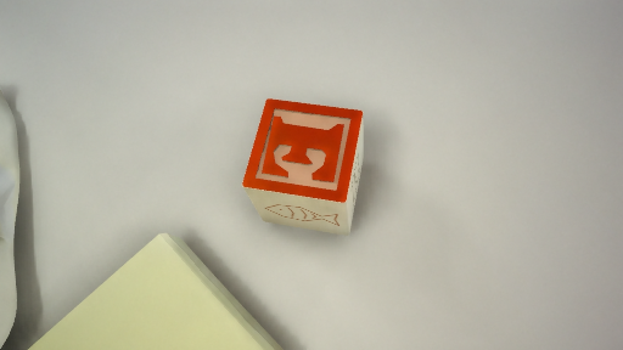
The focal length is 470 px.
Q: Say the depth of the spot at (304,280).
a. 150 mm
b. 37 mm
c. 75 mm
d. 301 mm
A: a
Q: how far away is the letter cube at (321,164) from the camera in this shot
a. 537 mm
b. 132 mm
c. 267 mm
A: b
Q: What's the extra depth of the spot at (127,116) beyond the spot at (563,272)?
a. 14 mm
b. 36 mm
c. 22 mm
d. 57 mm
A: b
Q: How far is the spot at (89,264) from where the picture was taken?
a. 158 mm
b. 314 mm
A: a
Q: i need the depth for the spot at (147,315)
a. 996 mm
b. 266 mm
c. 515 mm
d. 137 mm
A: d
Q: how far away is the spot at (383,270) from the camera in this shot
a. 235 mm
b. 149 mm
A: b
Q: How far does the camera sit from the spot at (475,224)?
a. 103 mm
b. 335 mm
c. 226 mm
d. 153 mm
A: d
Q: I want to know how far the letter cube at (321,164) is from the spot at (563,272).
a. 41 mm
b. 334 mm
c. 166 mm
d. 83 mm
A: d
